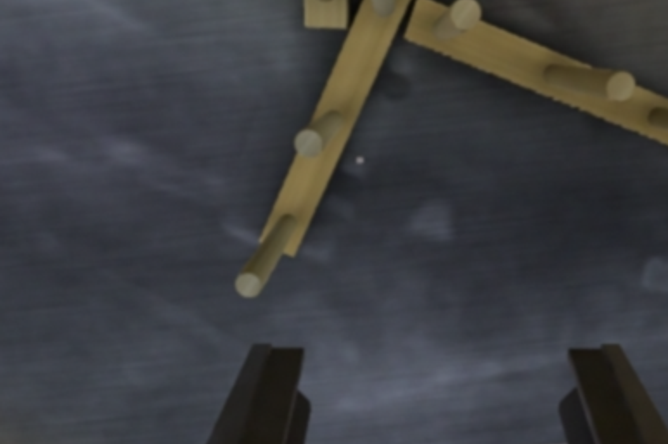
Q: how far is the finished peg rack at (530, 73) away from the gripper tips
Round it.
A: Around 7 inches
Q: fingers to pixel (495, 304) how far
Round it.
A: Around 7 inches
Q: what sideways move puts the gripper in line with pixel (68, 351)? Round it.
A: Left: 7 inches
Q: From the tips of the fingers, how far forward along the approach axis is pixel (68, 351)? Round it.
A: Around 6 inches
